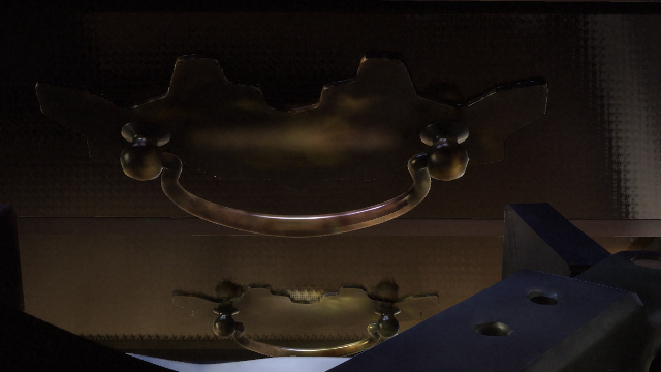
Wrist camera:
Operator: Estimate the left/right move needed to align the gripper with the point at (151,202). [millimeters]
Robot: 33 mm left
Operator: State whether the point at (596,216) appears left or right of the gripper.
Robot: Right
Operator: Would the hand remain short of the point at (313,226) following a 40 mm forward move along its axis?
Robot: Nope
